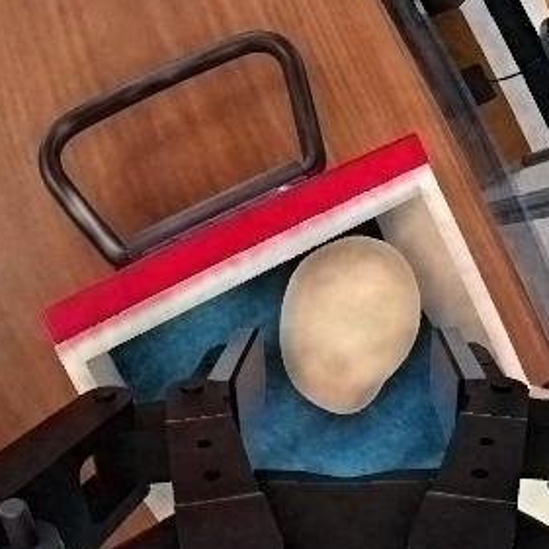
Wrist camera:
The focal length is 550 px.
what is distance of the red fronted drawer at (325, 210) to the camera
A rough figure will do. That's 14 centimeters.
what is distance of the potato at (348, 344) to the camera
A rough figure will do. That's 15 centimeters.
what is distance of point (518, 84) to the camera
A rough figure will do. That's 95 centimeters.
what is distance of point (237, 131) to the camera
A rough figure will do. That's 22 centimeters.
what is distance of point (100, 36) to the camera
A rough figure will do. That's 21 centimeters.
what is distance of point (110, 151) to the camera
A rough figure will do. That's 21 centimeters.
